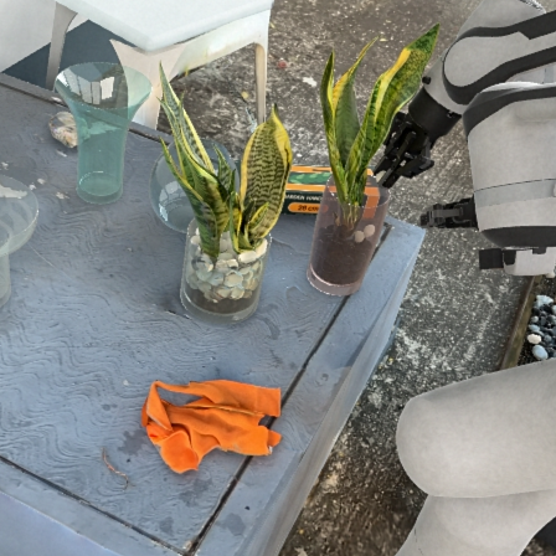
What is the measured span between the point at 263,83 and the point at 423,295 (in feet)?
2.320

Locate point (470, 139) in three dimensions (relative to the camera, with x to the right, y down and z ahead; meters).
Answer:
(0.211, -0.152, 0.986)

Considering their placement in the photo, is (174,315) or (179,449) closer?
(179,449)

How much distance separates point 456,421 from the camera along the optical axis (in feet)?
2.626

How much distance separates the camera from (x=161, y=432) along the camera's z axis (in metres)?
1.213

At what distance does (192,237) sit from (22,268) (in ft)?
0.979

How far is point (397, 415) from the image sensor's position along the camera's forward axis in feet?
5.742

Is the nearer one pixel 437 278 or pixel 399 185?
pixel 437 278

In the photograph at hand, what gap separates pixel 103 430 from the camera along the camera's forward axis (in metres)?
1.214

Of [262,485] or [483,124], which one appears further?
[262,485]

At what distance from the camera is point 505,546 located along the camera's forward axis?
909 millimetres

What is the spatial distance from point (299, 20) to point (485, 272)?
1.346 meters

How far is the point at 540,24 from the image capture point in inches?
43.15

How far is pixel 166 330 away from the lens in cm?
138.8

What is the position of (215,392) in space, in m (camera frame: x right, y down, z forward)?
(-0.091, 0.166, 1.259)

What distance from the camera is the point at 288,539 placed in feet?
4.892

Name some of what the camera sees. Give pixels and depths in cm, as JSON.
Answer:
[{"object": "white plastic chair", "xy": [237, 14], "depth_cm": 205.6}, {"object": "snake plant", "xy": [350, 155], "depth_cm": 138.4}, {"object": "orange cloth", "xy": [235, 410], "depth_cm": 126.5}]

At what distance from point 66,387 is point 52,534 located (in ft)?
0.749
